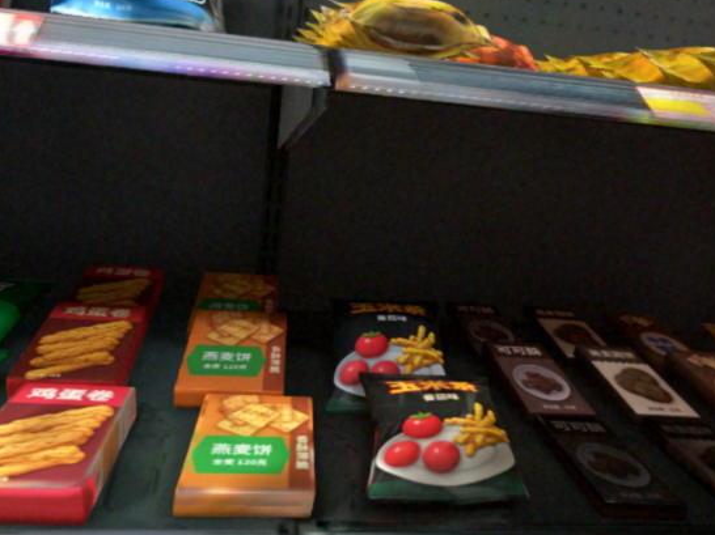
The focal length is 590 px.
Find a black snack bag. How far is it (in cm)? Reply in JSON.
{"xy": [438, 442], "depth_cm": 45.4}
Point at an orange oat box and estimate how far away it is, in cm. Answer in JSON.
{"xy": [248, 347], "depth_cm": 59.4}
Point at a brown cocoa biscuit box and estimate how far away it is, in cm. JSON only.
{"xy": [601, 457], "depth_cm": 50.5}
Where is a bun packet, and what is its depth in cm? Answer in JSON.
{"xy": [385, 15], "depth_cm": 39.1}
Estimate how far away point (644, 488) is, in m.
0.468
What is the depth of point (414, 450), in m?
0.445
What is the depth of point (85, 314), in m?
0.603
